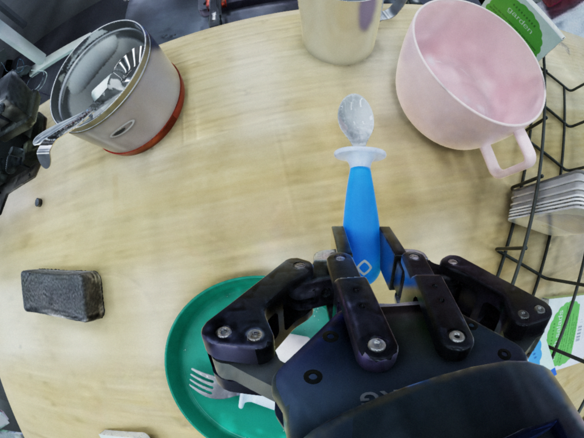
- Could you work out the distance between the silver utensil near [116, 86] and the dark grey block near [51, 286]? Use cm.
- Measured in 3D, the distance from the silver utensil near [116, 86] to the dark grey block near [51, 286] is 21.4 cm.
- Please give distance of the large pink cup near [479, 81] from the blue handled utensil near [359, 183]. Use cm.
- The actual distance between the large pink cup near [479, 81] and the blue handled utensil near [359, 183] is close to 21.2 cm.
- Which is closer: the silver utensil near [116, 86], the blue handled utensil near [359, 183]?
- Of the blue handled utensil near [359, 183] and the silver utensil near [116, 86], the one nearer the lens is the blue handled utensil.
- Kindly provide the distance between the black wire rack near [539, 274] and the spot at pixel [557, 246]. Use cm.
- The actual distance between the black wire rack near [539, 274] and the spot at pixel [557, 246] is close to 4.7 cm.
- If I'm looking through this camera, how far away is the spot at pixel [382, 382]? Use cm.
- The spot at pixel [382, 382] sits 6.5 cm from the camera.
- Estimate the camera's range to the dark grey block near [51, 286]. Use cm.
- Looking through the camera, the dark grey block near [51, 286] is about 22.5 cm away.
